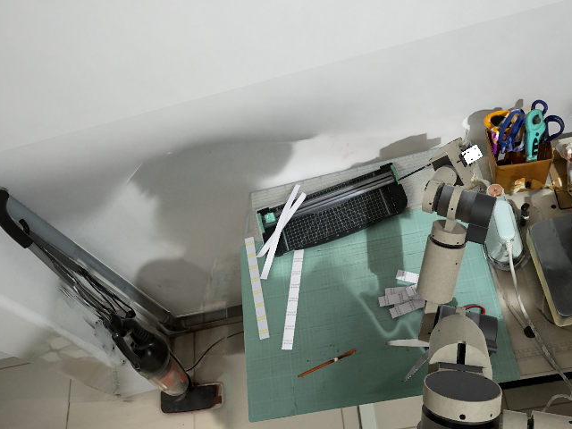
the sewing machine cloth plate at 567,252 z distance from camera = 1.23 meters.
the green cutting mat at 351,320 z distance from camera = 1.39 meters.
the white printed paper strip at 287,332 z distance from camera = 1.42 meters.
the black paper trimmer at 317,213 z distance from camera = 1.54 meters.
